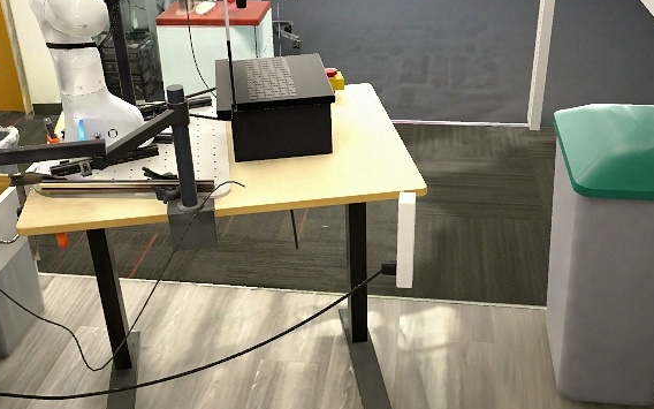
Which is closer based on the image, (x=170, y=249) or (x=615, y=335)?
(x=615, y=335)

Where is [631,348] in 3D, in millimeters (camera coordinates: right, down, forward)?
(878, 415, 2301)

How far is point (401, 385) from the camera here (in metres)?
2.507

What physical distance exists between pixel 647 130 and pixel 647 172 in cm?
18.6

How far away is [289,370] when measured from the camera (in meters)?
2.576

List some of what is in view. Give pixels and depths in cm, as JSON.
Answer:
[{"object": "bin", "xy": [631, 220], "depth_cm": 207.9}, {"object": "laptop riser", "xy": [278, 133], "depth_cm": 188.5}]

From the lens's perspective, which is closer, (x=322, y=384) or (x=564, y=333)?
(x=564, y=333)

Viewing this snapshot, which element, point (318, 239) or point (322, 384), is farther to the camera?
point (318, 239)

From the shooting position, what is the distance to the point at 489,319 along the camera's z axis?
2.796 metres

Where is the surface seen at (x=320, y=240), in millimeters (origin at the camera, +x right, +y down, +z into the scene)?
(-27, 149, 3284)

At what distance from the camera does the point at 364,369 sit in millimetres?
2409

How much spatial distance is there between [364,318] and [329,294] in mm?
480

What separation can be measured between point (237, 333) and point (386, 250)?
2.503 feet

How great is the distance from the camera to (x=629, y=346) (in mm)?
2298

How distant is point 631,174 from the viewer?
2.042 meters

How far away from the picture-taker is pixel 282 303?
2.900m

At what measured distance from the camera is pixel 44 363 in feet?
8.611

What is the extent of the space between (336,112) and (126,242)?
148.8 cm
